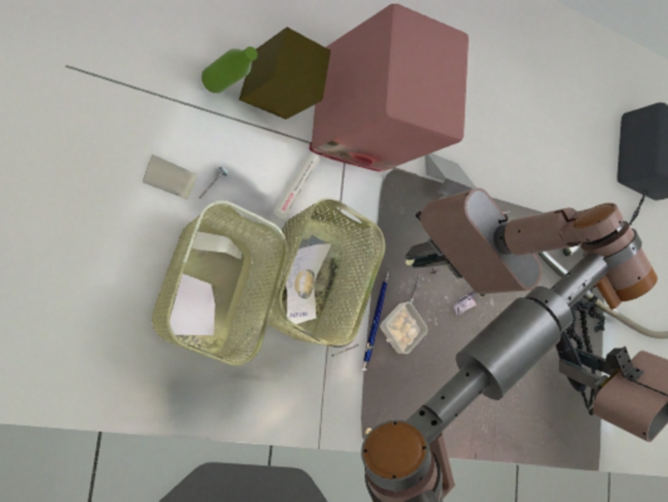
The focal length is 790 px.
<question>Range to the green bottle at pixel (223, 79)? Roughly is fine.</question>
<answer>Around 95 cm.</answer>
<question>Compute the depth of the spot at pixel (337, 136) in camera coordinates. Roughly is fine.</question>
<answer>Close to 101 cm.</answer>
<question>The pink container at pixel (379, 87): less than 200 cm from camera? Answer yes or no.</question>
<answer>yes</answer>
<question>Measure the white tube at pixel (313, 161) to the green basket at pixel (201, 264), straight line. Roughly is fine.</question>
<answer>~21 cm</answer>
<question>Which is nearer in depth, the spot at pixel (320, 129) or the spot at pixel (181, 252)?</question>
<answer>Going with the spot at pixel (181, 252).</answer>
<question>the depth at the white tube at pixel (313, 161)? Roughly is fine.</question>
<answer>Approximately 105 cm.</answer>
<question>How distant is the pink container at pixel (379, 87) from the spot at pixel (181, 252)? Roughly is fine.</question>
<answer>Roughly 31 cm.</answer>
